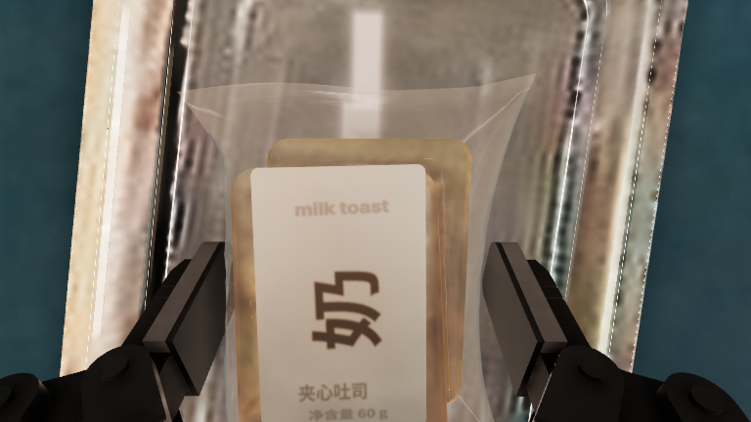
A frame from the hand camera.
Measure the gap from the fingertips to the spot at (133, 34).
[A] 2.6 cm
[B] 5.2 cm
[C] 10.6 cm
[C] 10.6 cm
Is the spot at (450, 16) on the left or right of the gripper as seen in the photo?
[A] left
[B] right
[B] right
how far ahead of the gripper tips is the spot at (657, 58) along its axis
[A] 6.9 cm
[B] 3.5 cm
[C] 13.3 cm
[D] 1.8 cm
[B] 3.5 cm
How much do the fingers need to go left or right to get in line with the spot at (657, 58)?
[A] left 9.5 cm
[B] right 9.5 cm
[B] right 9.5 cm
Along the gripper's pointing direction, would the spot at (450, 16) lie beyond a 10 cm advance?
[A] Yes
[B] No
[B] No
